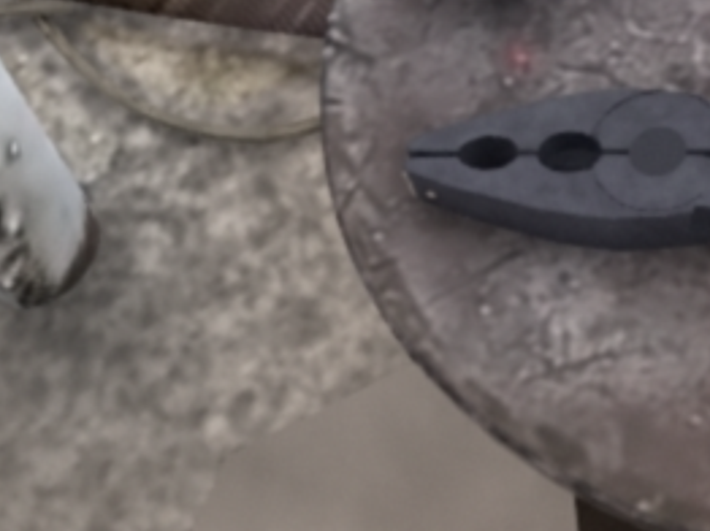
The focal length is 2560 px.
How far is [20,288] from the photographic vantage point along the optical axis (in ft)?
2.779

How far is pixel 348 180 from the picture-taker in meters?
0.519

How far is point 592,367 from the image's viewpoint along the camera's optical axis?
0.485m

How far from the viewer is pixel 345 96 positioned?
1.733ft

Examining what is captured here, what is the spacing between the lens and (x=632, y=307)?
19.26 inches

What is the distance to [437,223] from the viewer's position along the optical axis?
50.8cm

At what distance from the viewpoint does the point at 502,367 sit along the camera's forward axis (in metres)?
0.490

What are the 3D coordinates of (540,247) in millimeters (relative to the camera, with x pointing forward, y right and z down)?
(500, 36, -3)

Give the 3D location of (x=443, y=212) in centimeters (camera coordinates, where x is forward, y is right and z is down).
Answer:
(50.9, 1.7, -1.1)

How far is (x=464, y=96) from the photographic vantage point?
1.709 ft

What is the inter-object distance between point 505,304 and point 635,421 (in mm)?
36

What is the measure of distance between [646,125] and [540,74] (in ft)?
0.117

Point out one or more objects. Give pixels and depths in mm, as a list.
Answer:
- yellow handled pliers (573, 188): 488 mm
